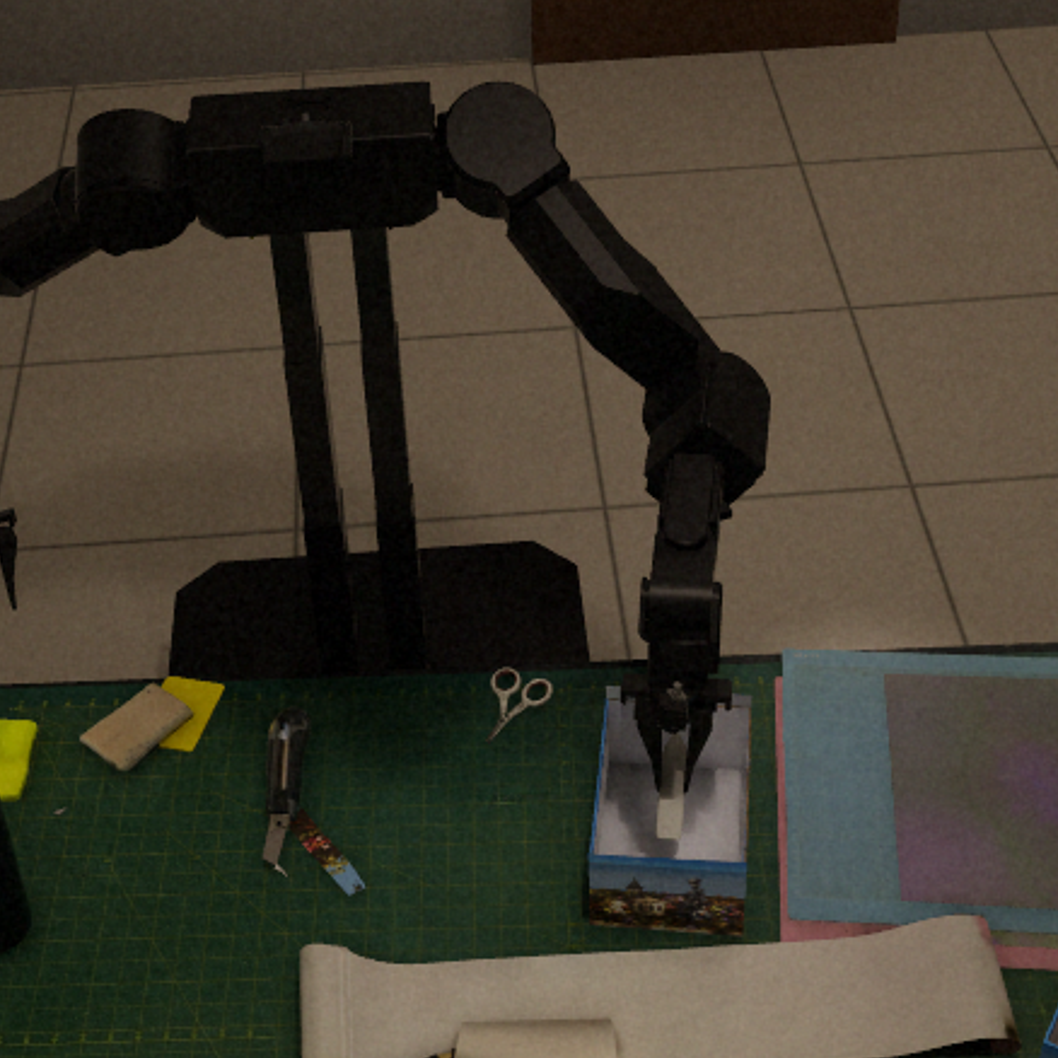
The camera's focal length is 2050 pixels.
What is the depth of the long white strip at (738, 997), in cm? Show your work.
Physical span ≈ 62.6 cm
Endpoints: (302, 1017), (1004, 985)
Span in the image = √((1004 - 302)² + (1017 - 985)²) = 703 px
Depth = focal length · physical span / span in the image = 2050 · 62.6 / 703 = 182.5 cm
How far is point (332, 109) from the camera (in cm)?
218.3
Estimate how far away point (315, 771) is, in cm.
209.6
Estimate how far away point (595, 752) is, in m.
2.100
